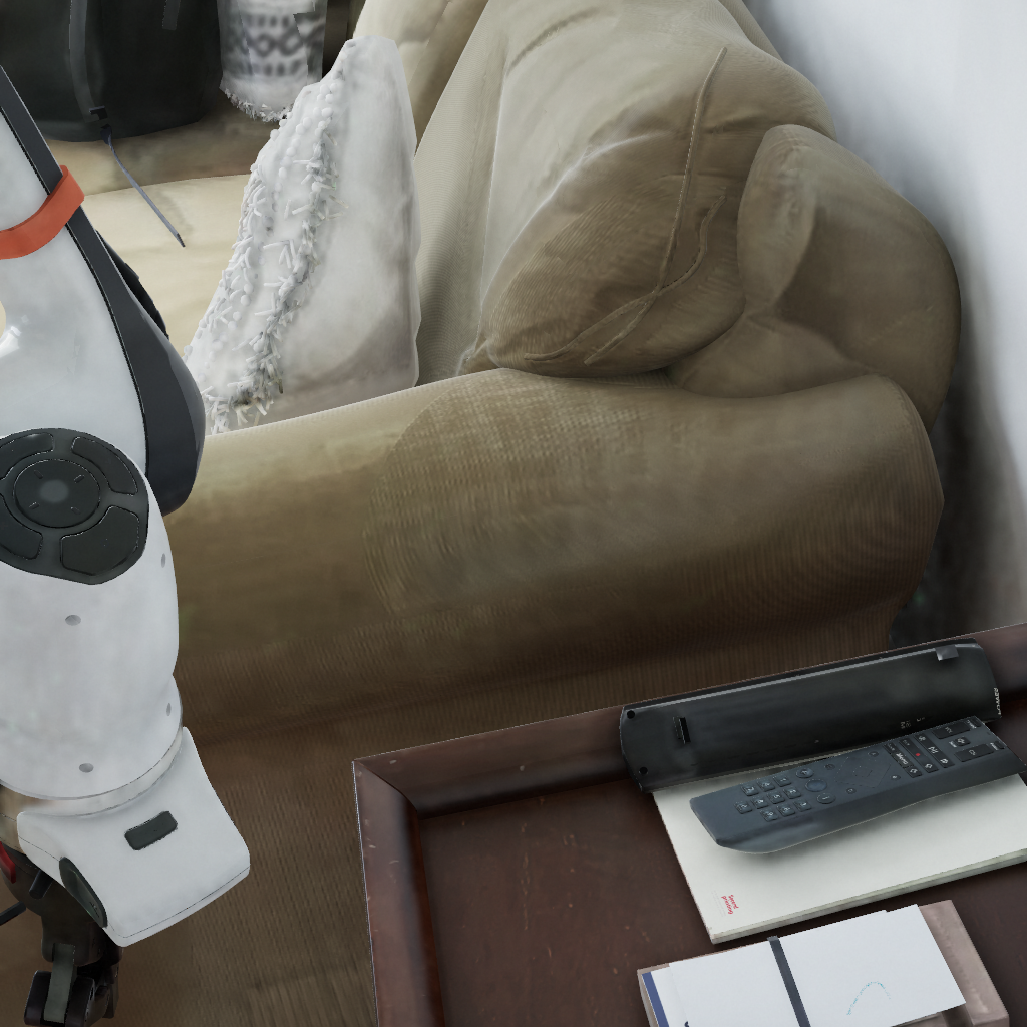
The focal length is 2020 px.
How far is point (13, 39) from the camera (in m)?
2.405
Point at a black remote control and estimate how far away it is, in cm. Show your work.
Pixel: (798, 816)
Opposite edges: (708, 832), (1004, 745)
Size in pixels = √((1004 - 708)² + (832 - 745)²) = 309 px
Physical size ≈ 17.0 cm
Depth = focal length × physical size / size in pixels = 2020 × 17.0 / 309 = 111.1 cm
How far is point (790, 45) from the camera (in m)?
1.870
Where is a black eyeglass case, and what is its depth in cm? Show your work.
Pixel: (818, 724)
Opposite edges: (621, 752), (993, 677)
Size in pixels = √((993 - 621)² + (752 - 677)²) = 379 px
Physical size ≈ 21.1 cm
Depth = focal length × physical size / size in pixels = 2020 × 21.1 / 379 = 112.5 cm
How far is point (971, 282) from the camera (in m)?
1.400
